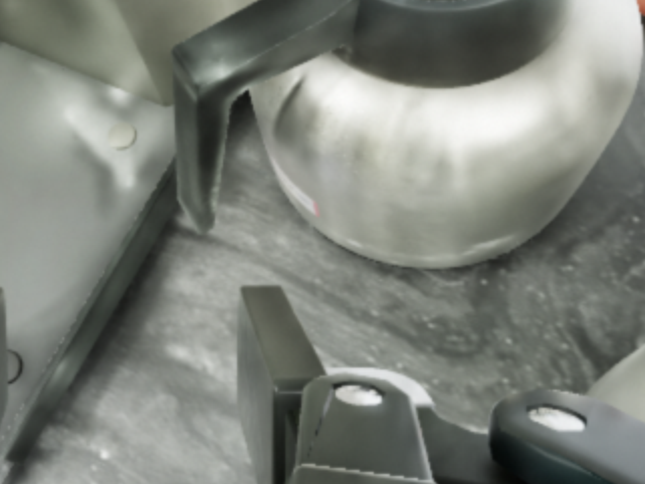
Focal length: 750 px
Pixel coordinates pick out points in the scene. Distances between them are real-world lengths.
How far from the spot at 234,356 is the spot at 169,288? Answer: approx. 51 mm
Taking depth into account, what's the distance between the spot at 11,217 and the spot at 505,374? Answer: approx. 271 mm
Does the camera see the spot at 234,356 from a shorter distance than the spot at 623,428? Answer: no
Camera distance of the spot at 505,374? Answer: approx. 383 mm
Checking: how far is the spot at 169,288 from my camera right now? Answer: approx. 403 mm
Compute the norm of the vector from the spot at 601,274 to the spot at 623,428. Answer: approx. 331 mm
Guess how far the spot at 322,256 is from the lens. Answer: approx. 407 mm
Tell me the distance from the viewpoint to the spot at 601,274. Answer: approx. 399 mm
